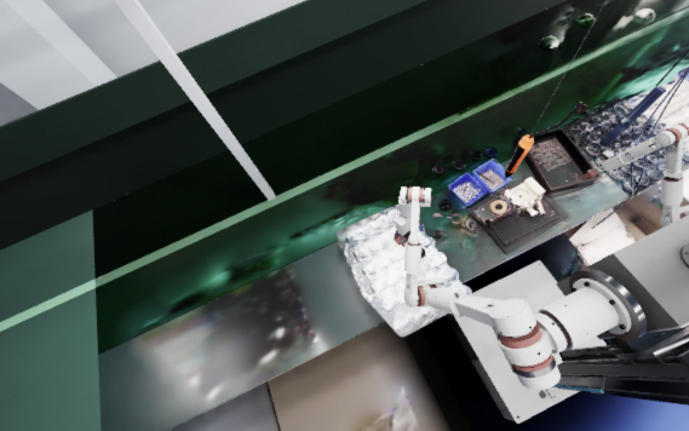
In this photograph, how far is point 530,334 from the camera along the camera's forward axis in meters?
0.655

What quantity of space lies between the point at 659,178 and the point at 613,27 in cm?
107.0

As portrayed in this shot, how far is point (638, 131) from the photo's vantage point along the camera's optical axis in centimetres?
147.7

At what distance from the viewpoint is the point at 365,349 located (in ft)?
5.103

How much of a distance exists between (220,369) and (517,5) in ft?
8.951

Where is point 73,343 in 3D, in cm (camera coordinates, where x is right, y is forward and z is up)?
(-126.3, 148.7, -59.5)

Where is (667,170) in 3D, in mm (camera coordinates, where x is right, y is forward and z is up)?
(1080, 1024, 152)

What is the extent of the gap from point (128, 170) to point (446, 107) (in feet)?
6.306

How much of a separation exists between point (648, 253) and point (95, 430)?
6.405 feet

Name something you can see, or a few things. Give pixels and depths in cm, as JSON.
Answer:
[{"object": "black jig tray", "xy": [517, 213], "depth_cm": 137.5}]

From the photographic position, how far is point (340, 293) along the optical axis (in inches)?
54.81

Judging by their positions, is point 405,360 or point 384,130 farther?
point 384,130

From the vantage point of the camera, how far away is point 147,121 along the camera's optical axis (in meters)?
2.087

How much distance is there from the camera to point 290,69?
2.100 m

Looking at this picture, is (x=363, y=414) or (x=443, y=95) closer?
(x=363, y=414)

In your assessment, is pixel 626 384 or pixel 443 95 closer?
pixel 626 384

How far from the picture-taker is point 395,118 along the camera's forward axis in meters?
1.780

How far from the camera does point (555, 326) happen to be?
659 millimetres
